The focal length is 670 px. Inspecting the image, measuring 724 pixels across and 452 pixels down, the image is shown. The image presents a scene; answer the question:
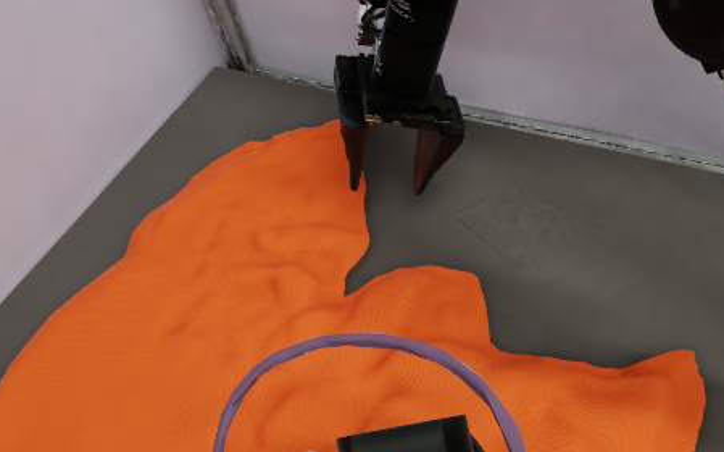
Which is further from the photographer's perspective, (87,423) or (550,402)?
(87,423)

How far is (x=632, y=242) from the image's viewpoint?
62.2cm

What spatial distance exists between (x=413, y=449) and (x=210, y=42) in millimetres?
754

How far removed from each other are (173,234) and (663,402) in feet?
1.584

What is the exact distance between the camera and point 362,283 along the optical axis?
0.643 metres

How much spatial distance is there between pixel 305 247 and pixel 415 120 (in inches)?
6.42

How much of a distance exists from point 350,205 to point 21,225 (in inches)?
13.27

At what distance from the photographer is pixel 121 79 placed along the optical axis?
2.536 feet

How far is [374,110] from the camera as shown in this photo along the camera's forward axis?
0.597m

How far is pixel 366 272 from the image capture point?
0.651m

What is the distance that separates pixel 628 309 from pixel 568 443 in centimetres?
15.0

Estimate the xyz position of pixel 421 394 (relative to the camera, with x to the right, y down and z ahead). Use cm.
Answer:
(4.9, 13.7, 53.7)

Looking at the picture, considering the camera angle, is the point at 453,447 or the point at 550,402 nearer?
the point at 453,447

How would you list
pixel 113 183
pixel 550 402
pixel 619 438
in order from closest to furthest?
pixel 619 438 → pixel 550 402 → pixel 113 183

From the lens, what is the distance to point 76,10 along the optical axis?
2.297ft

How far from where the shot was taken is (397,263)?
651 mm

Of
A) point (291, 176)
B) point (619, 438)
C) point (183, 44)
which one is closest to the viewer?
point (619, 438)

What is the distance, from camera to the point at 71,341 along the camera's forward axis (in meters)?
0.629

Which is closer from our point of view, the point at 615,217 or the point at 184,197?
the point at 615,217

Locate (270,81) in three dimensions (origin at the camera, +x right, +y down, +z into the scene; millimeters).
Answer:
(-116, -183, 868)

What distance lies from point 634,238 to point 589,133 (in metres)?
0.186

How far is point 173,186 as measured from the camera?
2.532 feet

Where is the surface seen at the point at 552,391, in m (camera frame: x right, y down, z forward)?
(0.150, 0.130, 0.518)
